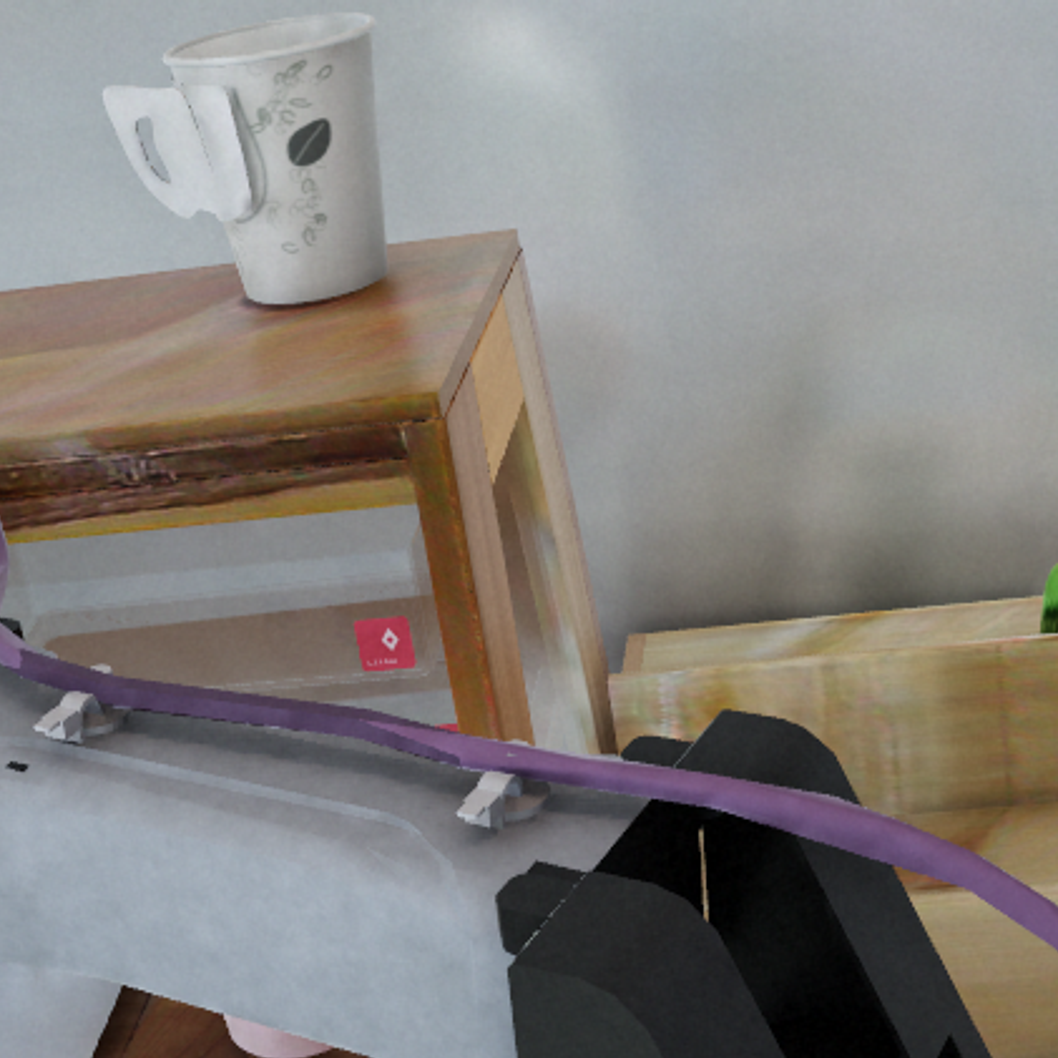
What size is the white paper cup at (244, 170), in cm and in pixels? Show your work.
Physical size ≈ 10.3 cm
Edge pixels: (238, 28), (251, 298)
Size in pixels = √((251 − 238)² + (298 − 28)²) = 270 px
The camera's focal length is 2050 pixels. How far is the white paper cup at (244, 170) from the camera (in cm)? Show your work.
Depth = focal length × physical size ÷ size in pixels = 2050 × 10.3 ÷ 270 = 78.2 cm
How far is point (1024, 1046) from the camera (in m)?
0.83
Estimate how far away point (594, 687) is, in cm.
89.6
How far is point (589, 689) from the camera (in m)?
0.88
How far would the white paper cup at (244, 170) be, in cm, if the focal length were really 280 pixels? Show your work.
Depth = focal length × physical size ÷ size in pixels = 280 × 10.3 ÷ 270 = 10.7 cm
